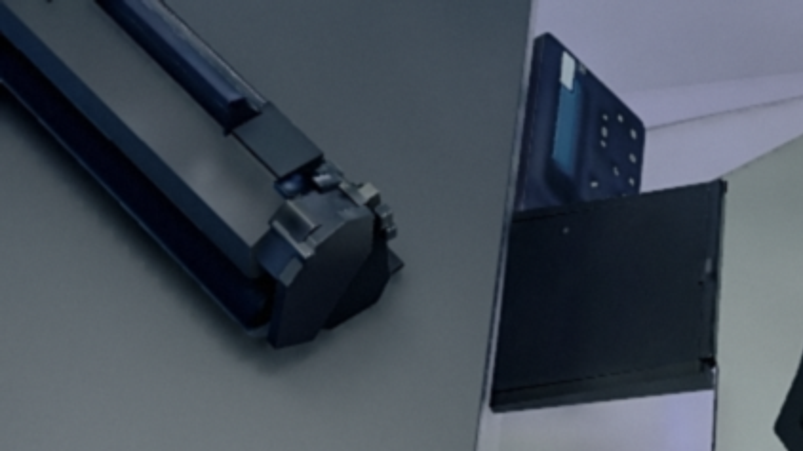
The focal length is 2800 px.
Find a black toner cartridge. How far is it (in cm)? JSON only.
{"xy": [238, 217], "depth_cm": 107.7}
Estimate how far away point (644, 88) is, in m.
1.55
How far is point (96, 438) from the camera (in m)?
1.08
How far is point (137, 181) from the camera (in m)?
1.12
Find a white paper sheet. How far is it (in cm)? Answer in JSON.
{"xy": [737, 94], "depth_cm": 155.0}
